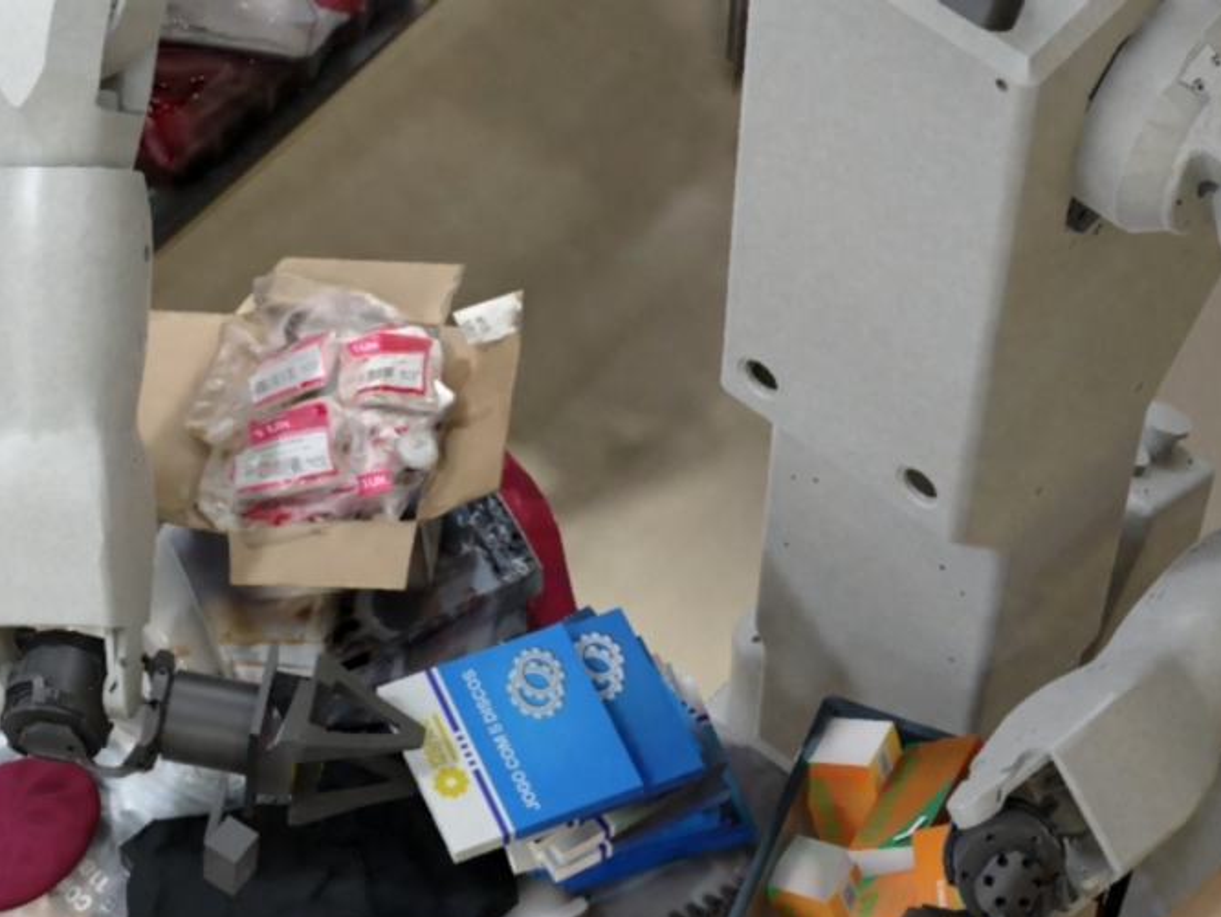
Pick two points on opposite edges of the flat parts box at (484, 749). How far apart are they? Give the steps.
True size ≈ 12.6 cm
Opposite edges: (414, 776), (604, 706)
Size in the image = √((604 − 414)² + (776 − 706)²) = 202 px
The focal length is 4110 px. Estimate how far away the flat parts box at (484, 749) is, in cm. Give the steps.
Depth = focal length × true size / size in the image = 4110 × 12.6 / 202 = 256.4 cm
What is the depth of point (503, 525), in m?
2.652
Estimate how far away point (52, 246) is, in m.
2.438
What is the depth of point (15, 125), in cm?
244.3
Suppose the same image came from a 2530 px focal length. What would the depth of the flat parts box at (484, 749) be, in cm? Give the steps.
Depth = focal length × true size / size in the image = 2530 × 12.6 / 202 = 157.8 cm
